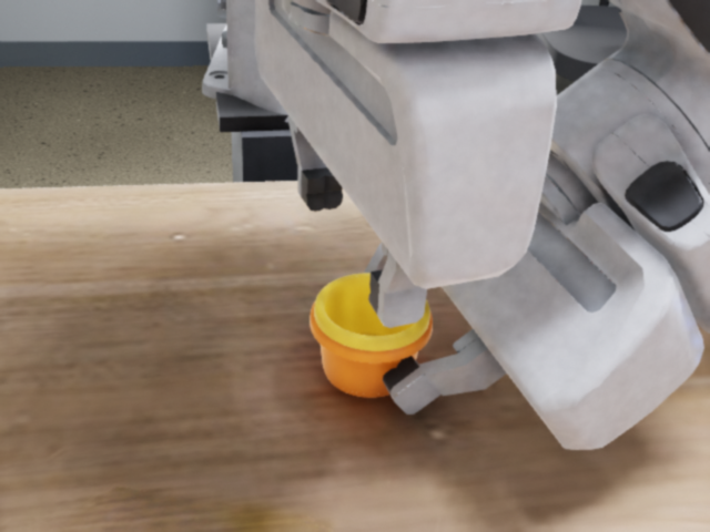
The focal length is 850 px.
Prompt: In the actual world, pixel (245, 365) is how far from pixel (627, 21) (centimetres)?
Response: 23.2 centimeters

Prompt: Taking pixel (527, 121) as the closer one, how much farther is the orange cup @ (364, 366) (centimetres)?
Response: 12.9 centimeters

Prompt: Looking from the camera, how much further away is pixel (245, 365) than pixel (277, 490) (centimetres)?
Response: 6.2 centimeters

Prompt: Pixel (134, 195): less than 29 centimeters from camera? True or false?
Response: false

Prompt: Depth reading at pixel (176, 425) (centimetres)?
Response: 36.8 centimeters

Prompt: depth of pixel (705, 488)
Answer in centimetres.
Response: 35.4 centimeters

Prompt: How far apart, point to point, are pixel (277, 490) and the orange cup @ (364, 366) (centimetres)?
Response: 6.6 centimeters

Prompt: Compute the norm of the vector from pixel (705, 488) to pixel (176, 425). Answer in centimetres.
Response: 22.5 centimeters

